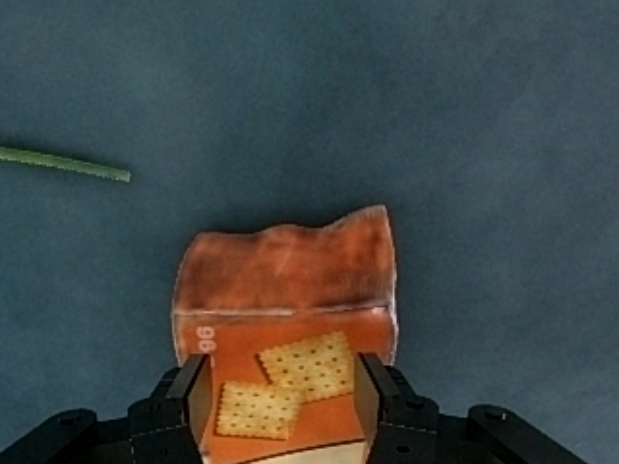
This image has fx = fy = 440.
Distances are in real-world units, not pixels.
Can you estimate how far the spot at (368, 310) is from the spot at (229, 432)?
0.087 metres.
Of the spot at (362, 403) and the spot at (554, 451), which lies nearer to the camera?
The spot at (554, 451).
From where this photo was taken, how far away is the spot at (296, 362)?
0.165 metres.
What is the distance between the spot at (554, 451) and the spot at (296, 362), measured point to point?
0.096 metres.
What is the distance between the camera and the spot at (563, 461)?
0.085 metres.
By what amount is the spot at (229, 432) deeper than the spot at (368, 310)?
0.024 metres.
How much distance separates the camera from the spot at (316, 381)?
0.170 metres.
How far is the spot at (563, 461) to the spot at (362, 403)?
0.063 metres.
